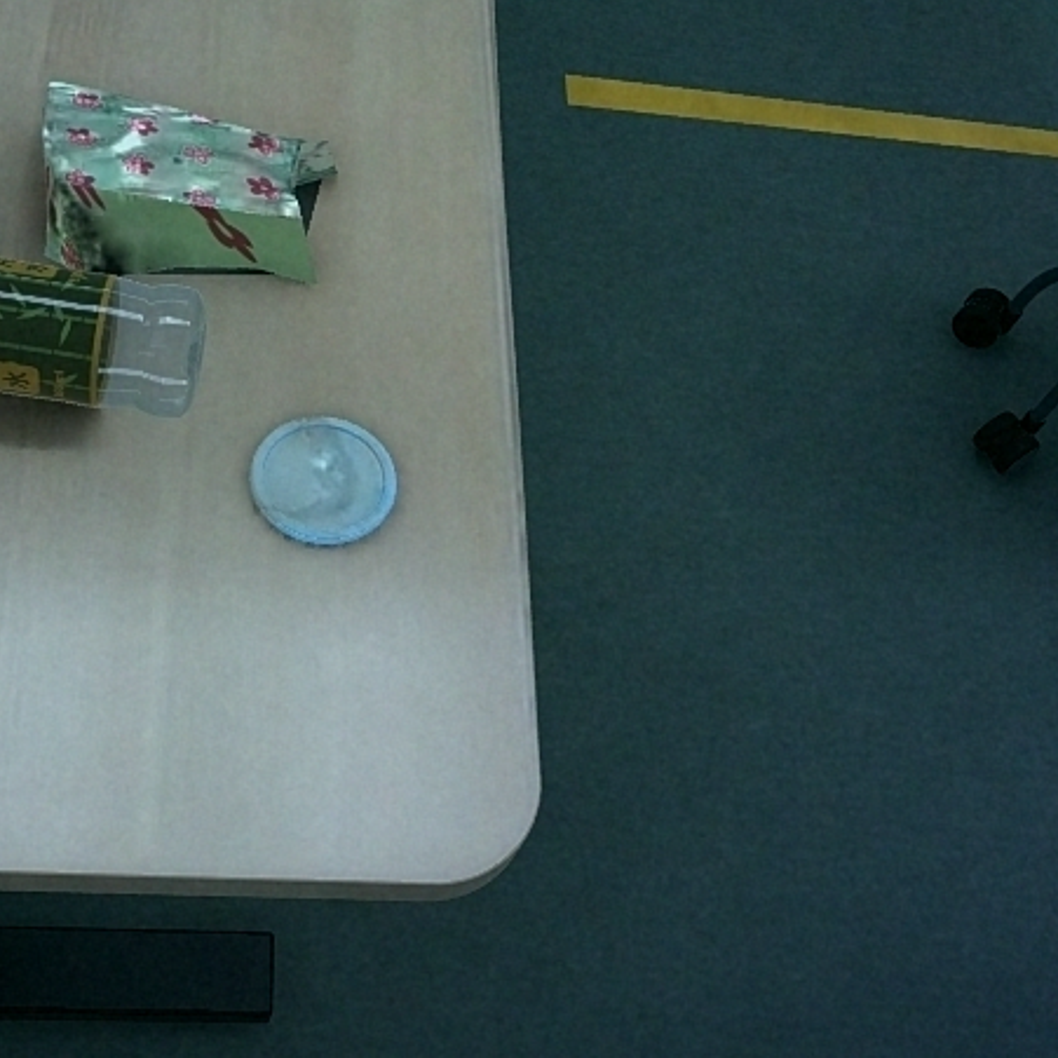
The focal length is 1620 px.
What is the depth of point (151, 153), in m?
0.838
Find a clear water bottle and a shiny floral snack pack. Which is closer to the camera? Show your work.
Clear water bottle: at (123, 343), depth ~ 75.0 cm
Shiny floral snack pack: at (120, 151), depth ~ 83.6 cm
Depths: 75.0 < 83.6
Closer: clear water bottle
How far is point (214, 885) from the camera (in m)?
0.691
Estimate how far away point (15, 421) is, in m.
0.786
